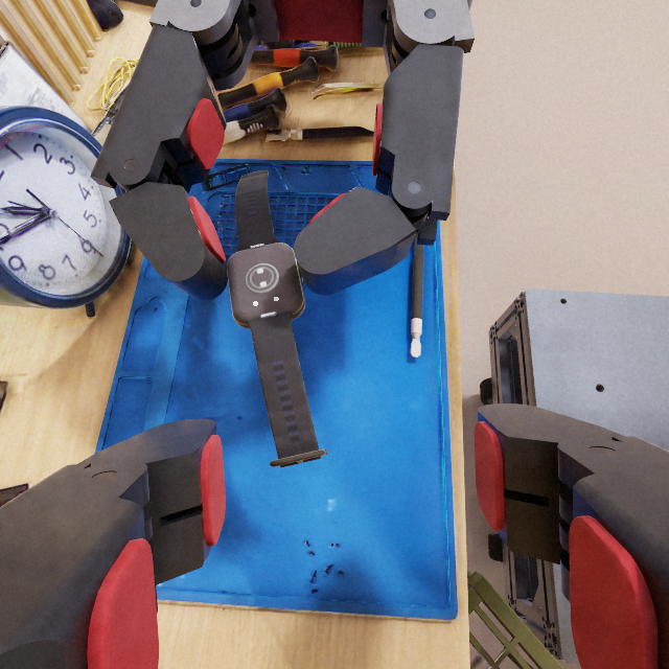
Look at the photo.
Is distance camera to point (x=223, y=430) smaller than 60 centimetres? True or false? True.
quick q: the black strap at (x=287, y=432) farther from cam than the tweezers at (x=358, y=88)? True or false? False.
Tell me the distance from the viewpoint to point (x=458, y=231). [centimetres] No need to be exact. 120 centimetres.
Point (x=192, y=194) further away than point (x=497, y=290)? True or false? False.
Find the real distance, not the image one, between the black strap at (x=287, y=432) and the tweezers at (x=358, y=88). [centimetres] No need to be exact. 32 centimetres.
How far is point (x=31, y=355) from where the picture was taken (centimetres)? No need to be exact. 29 centimetres.
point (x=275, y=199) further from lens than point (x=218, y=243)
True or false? True.
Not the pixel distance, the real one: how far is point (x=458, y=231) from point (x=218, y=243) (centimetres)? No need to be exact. 109 centimetres.
